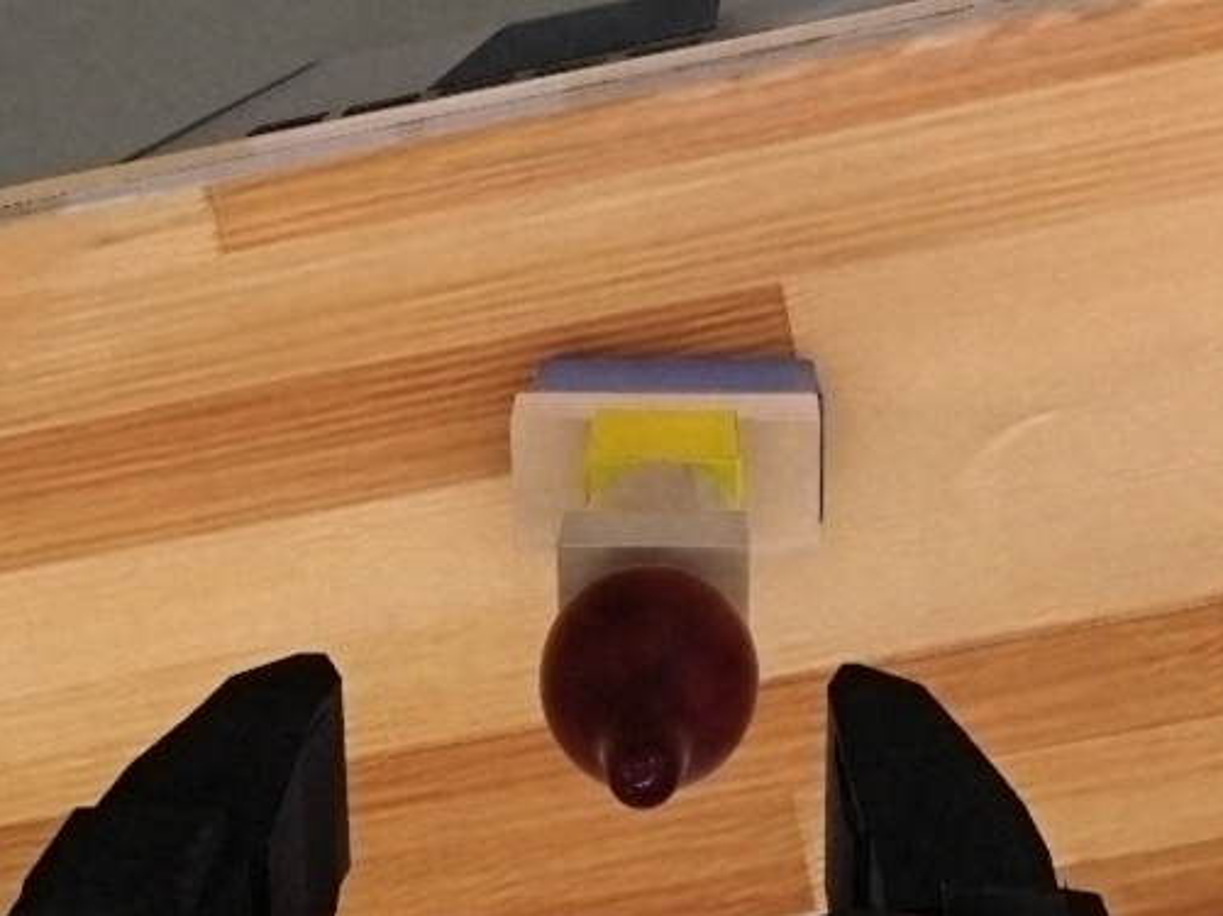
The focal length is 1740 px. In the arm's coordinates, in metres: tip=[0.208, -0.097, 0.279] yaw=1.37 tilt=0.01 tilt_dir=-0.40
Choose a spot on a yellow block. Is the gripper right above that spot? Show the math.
Yellow block: pixel (621, 443)
Going straight down, the gripper lands at: (645, 311)
Error right in the picture ≈ -0.003 m
Error up in the picture ≈ -0.008 m
Picture right, in the arm's axes = (cos(yaw), sin(yaw)) = (cos(1.37), sin(1.37)) = (0.199, 0.980)
Picture up, in the arm's axes = (-sin(yaw), cos(yaw)) = (-0.980, 0.199)
Move = error right · picture right + error up · picture up = -0.003 · (0.199, 0.980) + (-0.008) · (-0.980, 0.199) = (0.007, -0.005) m
Goal = tip + move = (0.208, -0.097) + (0.007, -0.005) = (0.215, -0.102) m
Distance to move = √(0.007² + (-0.005)²) = 0.009 m
Lined up (within 0.02 m)? 0.009 < 0.02, so yes
